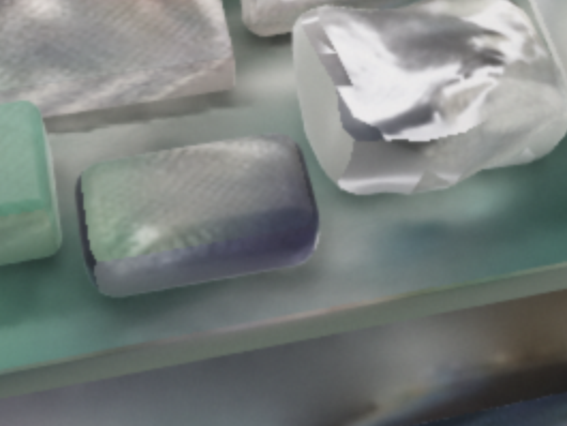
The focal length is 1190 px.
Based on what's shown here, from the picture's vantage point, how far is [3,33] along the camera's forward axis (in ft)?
2.452

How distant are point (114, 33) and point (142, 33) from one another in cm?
1.7

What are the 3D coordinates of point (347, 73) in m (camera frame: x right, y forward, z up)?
(0.038, 0.699, 0.082)

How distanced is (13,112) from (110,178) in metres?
0.070

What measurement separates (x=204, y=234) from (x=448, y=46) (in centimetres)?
18.4

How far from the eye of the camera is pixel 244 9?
782 mm

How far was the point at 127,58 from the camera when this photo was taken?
2.428 feet

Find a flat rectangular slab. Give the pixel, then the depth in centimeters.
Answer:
(140, 33), 75.0 centimeters

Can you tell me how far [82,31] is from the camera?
750 millimetres

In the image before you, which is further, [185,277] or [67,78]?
[67,78]

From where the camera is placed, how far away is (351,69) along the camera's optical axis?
699mm

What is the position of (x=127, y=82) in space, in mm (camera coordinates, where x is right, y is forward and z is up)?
(-97, 743, 81)

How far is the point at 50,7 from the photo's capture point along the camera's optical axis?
0.758m

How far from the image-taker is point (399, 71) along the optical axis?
0.696m

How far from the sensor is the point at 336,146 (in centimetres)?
70.4

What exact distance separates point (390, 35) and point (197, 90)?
13.4 centimetres
